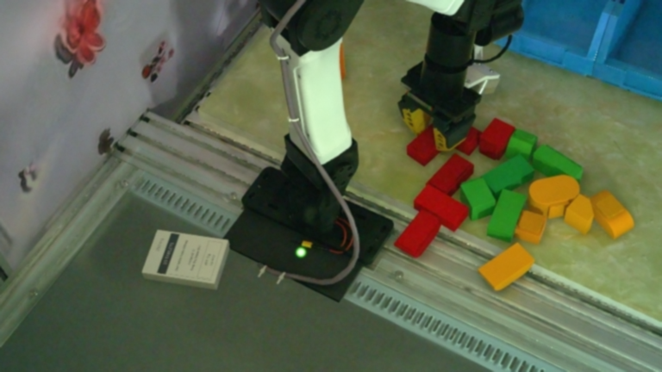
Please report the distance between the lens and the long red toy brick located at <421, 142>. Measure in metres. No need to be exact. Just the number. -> 1.3
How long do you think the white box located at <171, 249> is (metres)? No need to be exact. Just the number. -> 0.1
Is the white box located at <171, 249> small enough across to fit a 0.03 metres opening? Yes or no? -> no
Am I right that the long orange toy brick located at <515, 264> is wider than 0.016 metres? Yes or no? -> yes
